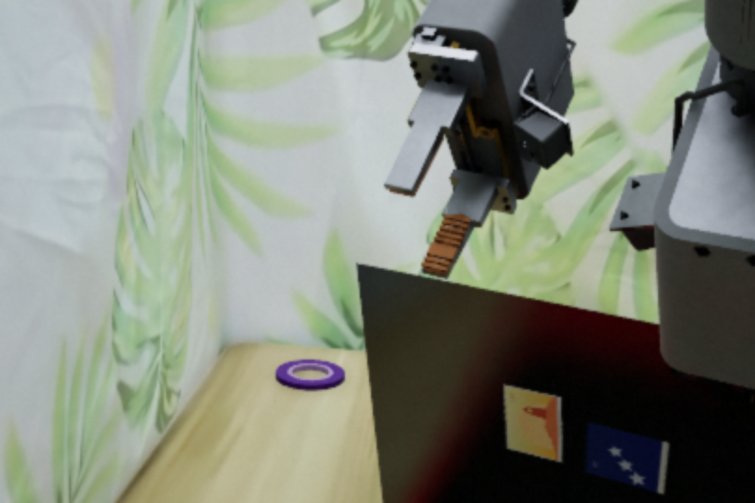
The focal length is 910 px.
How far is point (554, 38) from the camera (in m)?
0.520
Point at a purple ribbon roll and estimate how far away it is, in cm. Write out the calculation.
Position in the image: (295, 382)
Edges: (276, 375), (344, 375)
Span in pixels = 344 - 276 = 68 px
Actual span ~ 6.8 cm
Depth = focal length * actual span / span in pixels = 910 * 6.8 / 68 = 91.0 cm
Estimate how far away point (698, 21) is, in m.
0.911
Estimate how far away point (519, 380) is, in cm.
45.4
